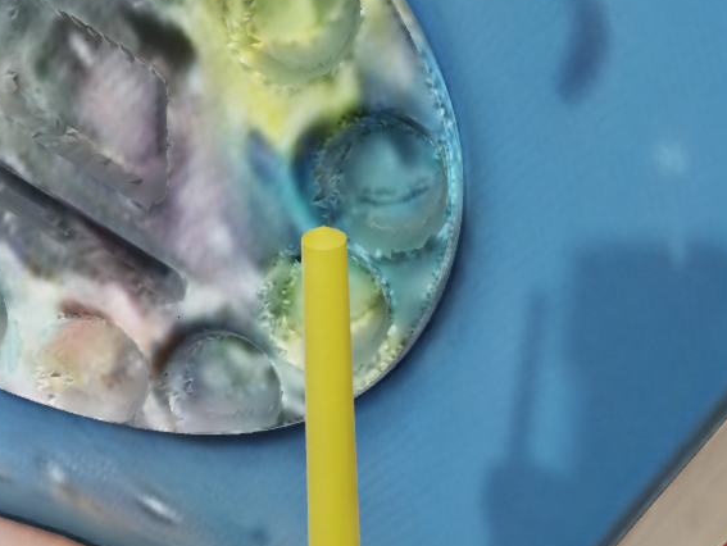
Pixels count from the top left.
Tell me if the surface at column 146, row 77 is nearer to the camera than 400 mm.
yes
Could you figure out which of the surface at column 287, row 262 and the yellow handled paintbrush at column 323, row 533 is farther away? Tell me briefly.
The surface at column 287, row 262.
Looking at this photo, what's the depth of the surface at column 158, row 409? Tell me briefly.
224 mm or so.
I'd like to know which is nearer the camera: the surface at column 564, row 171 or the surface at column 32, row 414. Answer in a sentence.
That would be the surface at column 564, row 171.
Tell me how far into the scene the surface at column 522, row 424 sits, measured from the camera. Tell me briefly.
Around 213 mm.
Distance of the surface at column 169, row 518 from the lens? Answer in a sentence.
It's roughly 244 mm from the lens.
